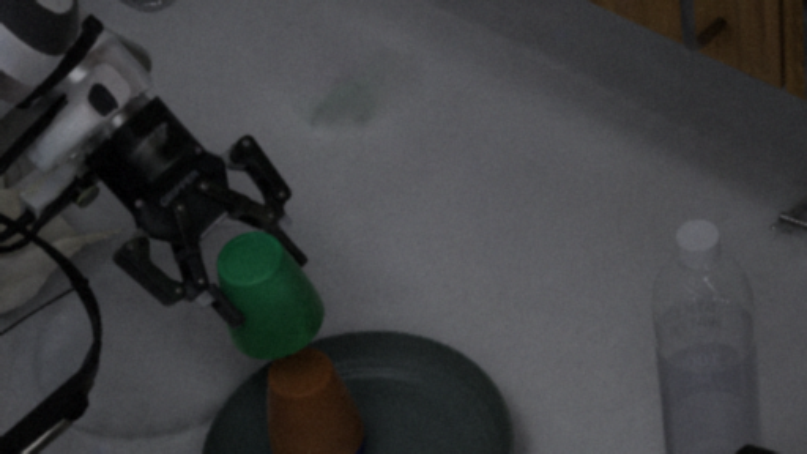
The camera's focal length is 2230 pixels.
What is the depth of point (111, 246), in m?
1.999
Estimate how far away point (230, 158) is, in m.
1.694
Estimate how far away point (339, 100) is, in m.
2.090
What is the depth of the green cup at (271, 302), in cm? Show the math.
Real size ≈ 9.9 cm
Edge pixels: (254, 231), (285, 356)
Size in the image = √((285 - 254)² + (356 - 231)²) = 129 px
Distance from the camera = focal length · real size / size in the image = 2230 · 9.9 / 129 = 171.1 cm
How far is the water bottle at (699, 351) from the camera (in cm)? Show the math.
Real size ≈ 7.0 cm
Edge pixels: (656, 354), (756, 348)
Size in the image = √((756 - 656)² + (354 - 348)²) = 100 px
Distance from the camera = focal length · real size / size in the image = 2230 · 7.0 / 100 = 156.1 cm
